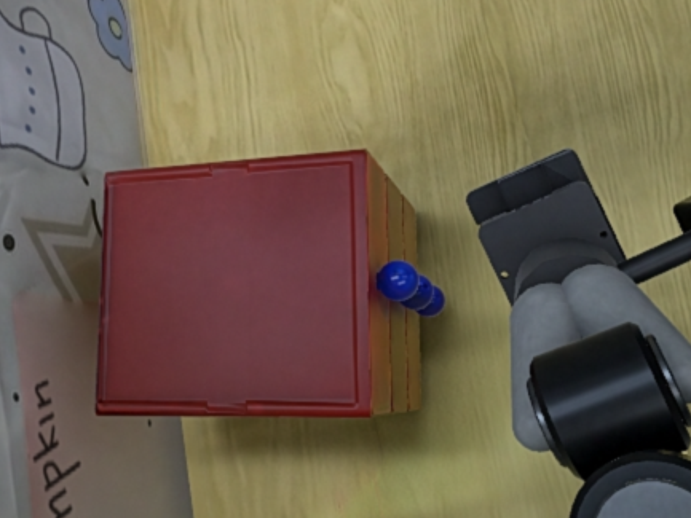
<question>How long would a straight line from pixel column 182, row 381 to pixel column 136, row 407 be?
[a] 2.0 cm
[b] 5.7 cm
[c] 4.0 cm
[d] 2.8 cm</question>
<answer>[c] 4.0 cm</answer>
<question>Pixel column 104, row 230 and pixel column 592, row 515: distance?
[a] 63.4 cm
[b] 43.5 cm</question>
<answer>[b] 43.5 cm</answer>
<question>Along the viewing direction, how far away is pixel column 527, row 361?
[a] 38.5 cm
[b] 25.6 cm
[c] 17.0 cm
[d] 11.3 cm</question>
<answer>[a] 38.5 cm</answer>
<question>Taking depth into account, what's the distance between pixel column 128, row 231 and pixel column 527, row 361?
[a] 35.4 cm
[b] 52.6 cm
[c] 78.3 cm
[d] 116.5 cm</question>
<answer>[a] 35.4 cm</answer>
